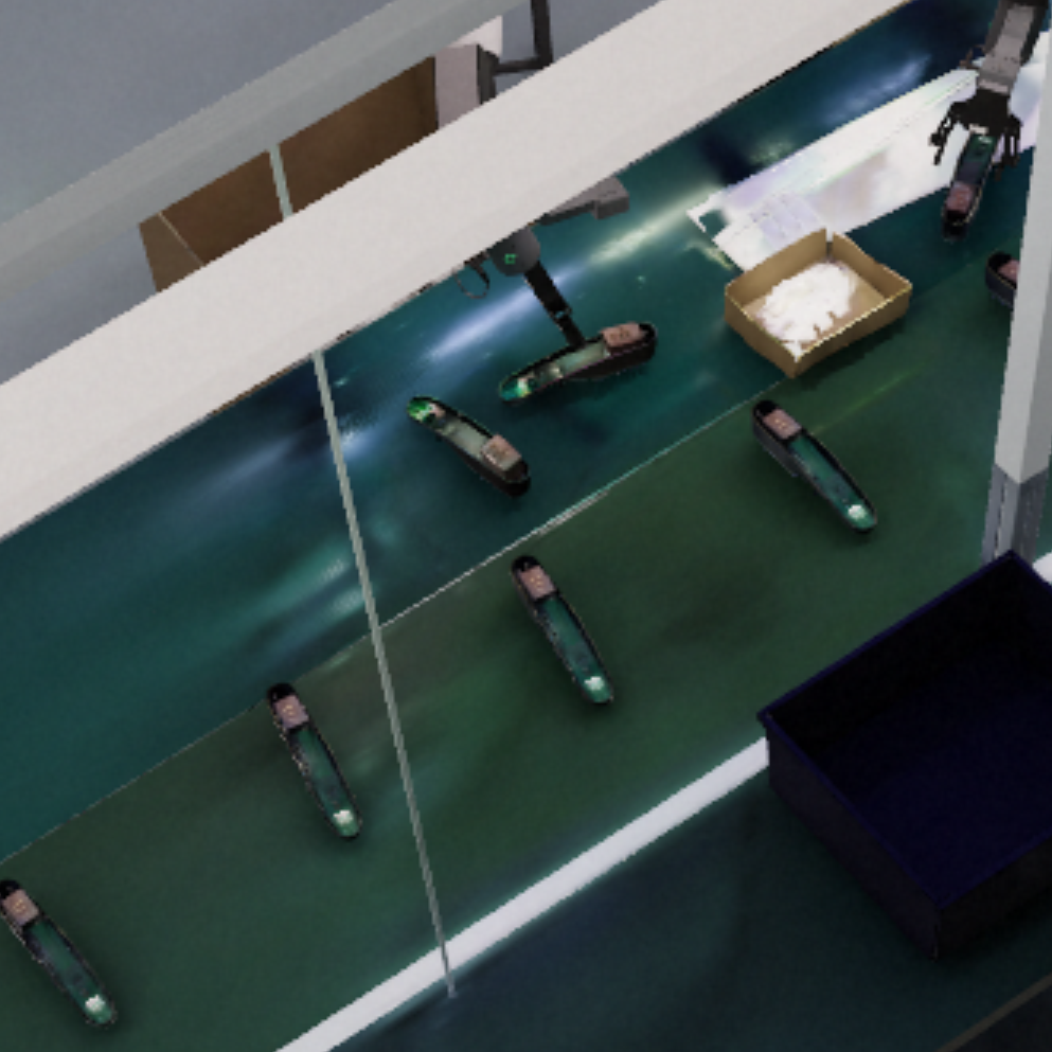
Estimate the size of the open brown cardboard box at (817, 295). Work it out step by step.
Actual size ~ 18.8 cm
Edges: (743, 338), (876, 262)
Size in pixels = sqrt((876 - 743)**2 + (338 - 262)**2) = 153 px
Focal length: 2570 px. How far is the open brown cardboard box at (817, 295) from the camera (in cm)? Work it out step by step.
Distance = focal length * actual size / size in pixels = 2570 * 18.8 / 153 = 315.8 cm
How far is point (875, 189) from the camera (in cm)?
330.2
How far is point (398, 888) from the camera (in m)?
2.870
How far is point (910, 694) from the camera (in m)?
2.881
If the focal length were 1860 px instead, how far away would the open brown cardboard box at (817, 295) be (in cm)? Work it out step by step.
Distance = focal length * actual size / size in pixels = 1860 * 18.8 / 153 = 228.5 cm
